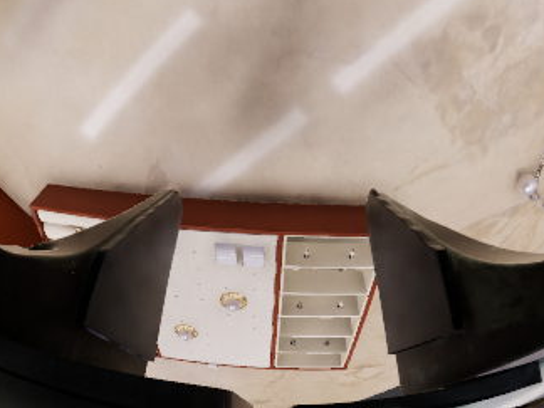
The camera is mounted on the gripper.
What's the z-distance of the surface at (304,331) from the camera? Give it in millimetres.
approximately 256 mm
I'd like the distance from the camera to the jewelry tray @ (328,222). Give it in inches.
approximately 7.8 in
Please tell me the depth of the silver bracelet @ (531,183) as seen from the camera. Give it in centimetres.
approximately 18.5 cm
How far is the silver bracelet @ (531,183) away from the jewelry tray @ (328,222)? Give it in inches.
approximately 4.9 in
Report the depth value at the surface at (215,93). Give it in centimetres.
approximately 17.3 cm
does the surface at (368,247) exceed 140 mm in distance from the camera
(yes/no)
yes
